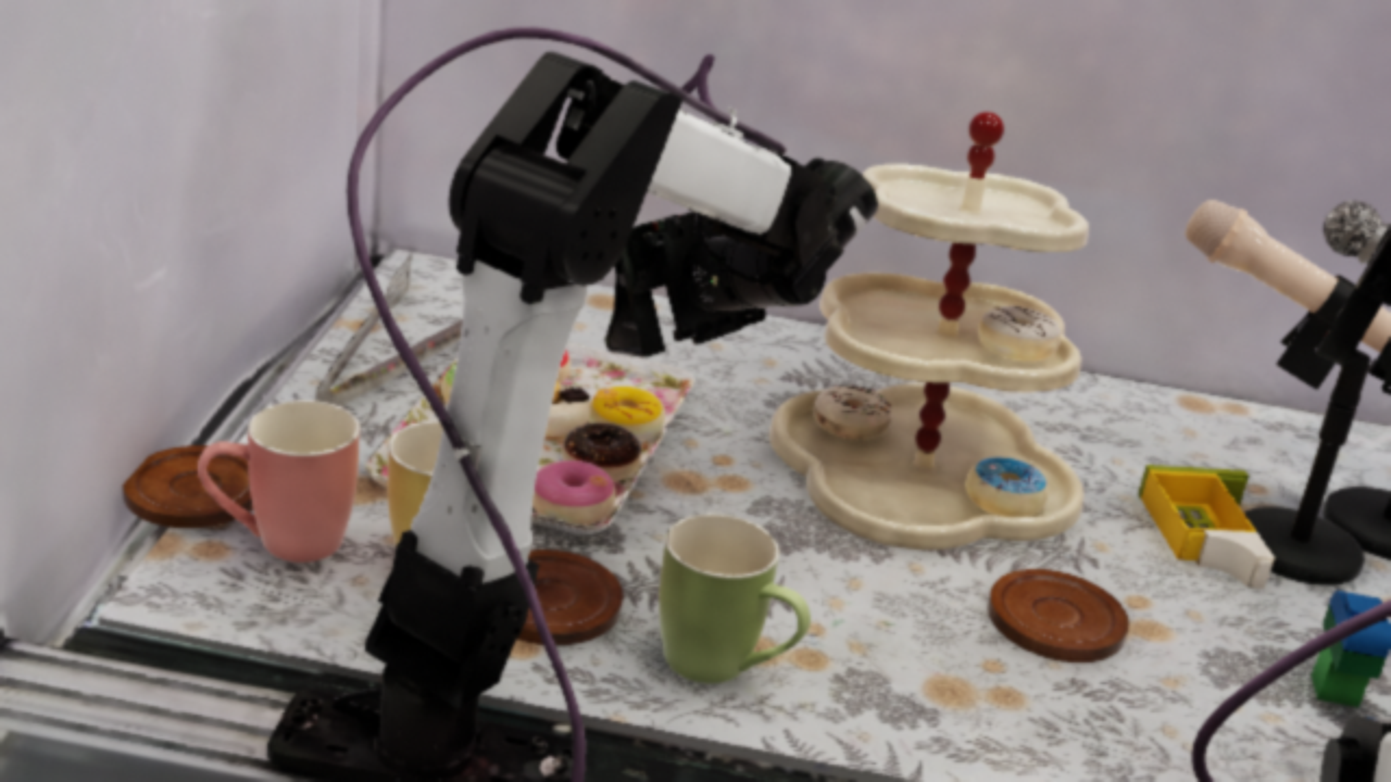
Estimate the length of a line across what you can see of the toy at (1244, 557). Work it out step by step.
Physical span ≈ 5.8 cm
Endpoints: (1202, 545), (1271, 565)
Span in pixels = √((1271 − 1202)² + (565 − 545)²) = 72 px
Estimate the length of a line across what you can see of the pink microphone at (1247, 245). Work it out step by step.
Physical span ≈ 12.7 cm
Endpoints: (1191, 217), (1333, 288)
Span in pixels = √((1333 − 1191)² + (288 − 217)²) = 159 px
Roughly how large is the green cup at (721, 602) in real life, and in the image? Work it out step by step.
Physical span ≈ 11.8 cm
Endpoints: (680, 519), (754, 666)
Span in pixels = √((754 − 680)² + (666 − 519)²) = 165 px
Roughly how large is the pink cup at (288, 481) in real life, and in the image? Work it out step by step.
Physical span ≈ 11.6 cm
Endpoints: (245, 525), (354, 417)
Span in pixels = √((354 − 245)² + (525 − 417)²) = 153 px
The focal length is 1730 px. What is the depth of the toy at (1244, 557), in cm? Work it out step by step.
Depth = focal length × physical span / span in pixels = 1730 × 5.8 / 72 = 139.4 cm
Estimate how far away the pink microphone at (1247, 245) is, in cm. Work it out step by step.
Depth = focal length × physical span / span in pixels = 1730 × 12.7 / 159 = 138.2 cm
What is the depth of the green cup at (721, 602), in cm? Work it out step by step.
Depth = focal length × physical span / span in pixels = 1730 × 11.8 / 165 = 123.7 cm
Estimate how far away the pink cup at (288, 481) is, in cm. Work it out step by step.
Depth = focal length × physical span / span in pixels = 1730 × 11.6 / 153 = 131.2 cm
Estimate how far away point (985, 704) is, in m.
1.27
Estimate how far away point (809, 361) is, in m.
1.73
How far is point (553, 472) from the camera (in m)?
1.42
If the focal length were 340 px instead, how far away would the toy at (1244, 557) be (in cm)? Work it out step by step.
Depth = focal length × physical span / span in pixels = 340 × 5.8 / 72 = 27.4 cm
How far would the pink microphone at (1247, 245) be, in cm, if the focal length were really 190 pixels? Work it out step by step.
Depth = focal length × physical span / span in pixels = 190 × 12.7 / 159 = 15.2 cm
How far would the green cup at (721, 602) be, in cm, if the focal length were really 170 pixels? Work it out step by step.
Depth = focal length × physical span / span in pixels = 170 × 11.8 / 165 = 12.2 cm
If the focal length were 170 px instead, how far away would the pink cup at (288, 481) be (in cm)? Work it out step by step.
Depth = focal length × physical span / span in pixels = 170 × 11.6 / 153 = 12.9 cm
